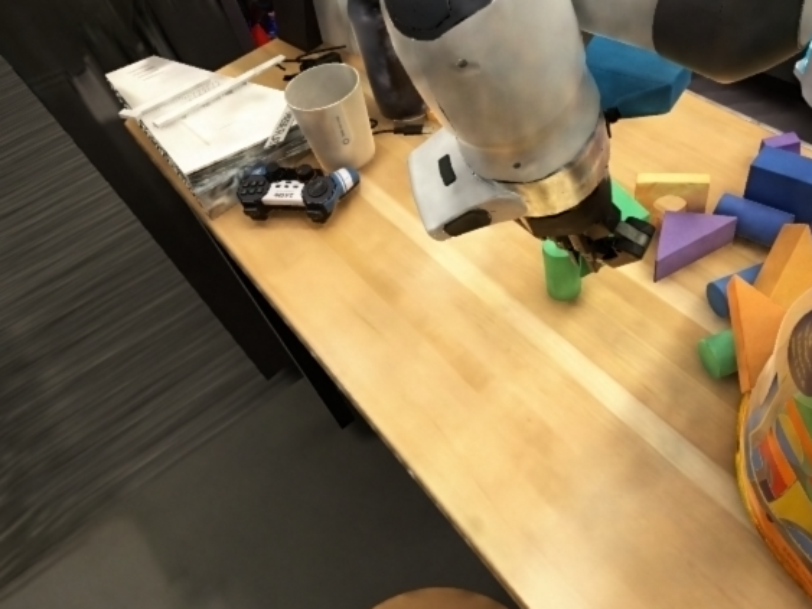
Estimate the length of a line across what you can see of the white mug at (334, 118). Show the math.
Physical size ≈ 8.8 cm
Edges: (300, 127), (367, 111)
Size in the image = sqrt((367 - 300)^2 + (127 - 111)^2) = 69 px
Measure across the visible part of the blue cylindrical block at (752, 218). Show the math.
Physical size ≈ 3.8 cm
Edges: (746, 238), (757, 203)
Size in the image = sqrt((757 - 746)^2 + (238 - 203)^2) = 37 px
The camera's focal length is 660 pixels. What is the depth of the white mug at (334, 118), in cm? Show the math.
Depth = focal length * physical size / size in the image = 660 * 8.8 / 69 = 84.2 cm
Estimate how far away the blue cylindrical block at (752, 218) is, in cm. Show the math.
Depth = focal length * physical size / size in the image = 660 * 3.8 / 37 = 67.8 cm
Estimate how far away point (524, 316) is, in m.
0.709
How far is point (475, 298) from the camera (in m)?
0.735
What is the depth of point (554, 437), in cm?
61.8
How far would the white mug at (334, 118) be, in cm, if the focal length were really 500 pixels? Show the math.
Depth = focal length * physical size / size in the image = 500 * 8.8 / 69 = 63.8 cm
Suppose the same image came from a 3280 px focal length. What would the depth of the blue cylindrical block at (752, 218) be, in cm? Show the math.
Depth = focal length * physical size / size in the image = 3280 * 3.8 / 37 = 336.9 cm
